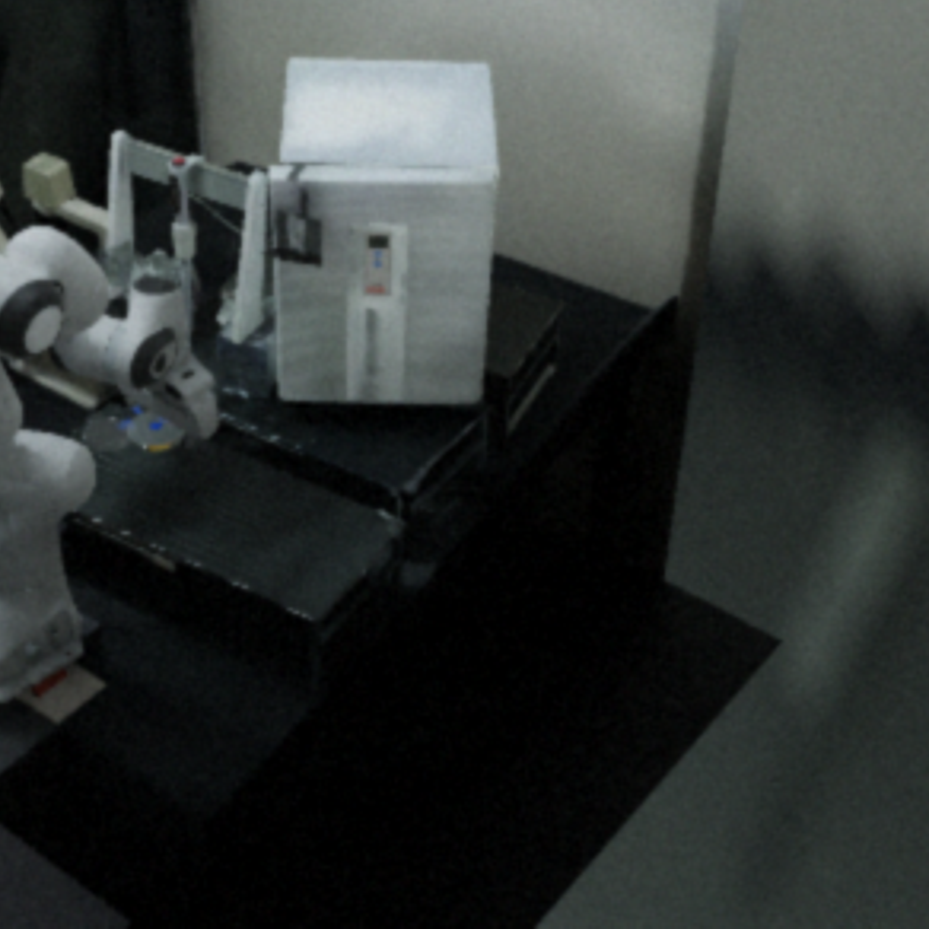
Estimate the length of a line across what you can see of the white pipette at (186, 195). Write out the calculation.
True size ≈ 16.9 cm
Edge pixels: (186, 156), (186, 257)
Size in pixels = 257 − 156 = 101 px
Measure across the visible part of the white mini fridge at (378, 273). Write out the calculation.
True size ≈ 57.8 cm
Edge pixels: (375, 406), (383, 61)
Size in pixels = √((383 − 375)² + (406 − 61)²) = 345 px
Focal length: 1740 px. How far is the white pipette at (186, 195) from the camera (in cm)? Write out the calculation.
Distance from the camera = focal length × true size ÷ size in pixels = 1740 × 16.9 ÷ 101 = 291.1 cm
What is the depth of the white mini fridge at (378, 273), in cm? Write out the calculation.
Distance from the camera = focal length × true size ÷ size in pixels = 1740 × 57.8 ÷ 345 = 291.5 cm
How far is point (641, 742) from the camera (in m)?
3.552
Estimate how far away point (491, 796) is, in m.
3.432
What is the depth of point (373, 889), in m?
3.255
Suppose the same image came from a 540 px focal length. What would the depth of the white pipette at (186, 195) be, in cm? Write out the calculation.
Distance from the camera = focal length × true size ÷ size in pixels = 540 × 16.9 ÷ 101 = 90.4 cm
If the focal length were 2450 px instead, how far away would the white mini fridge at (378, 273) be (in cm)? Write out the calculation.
Distance from the camera = focal length × true size ÷ size in pixels = 2450 × 57.8 ÷ 345 = 410.5 cm
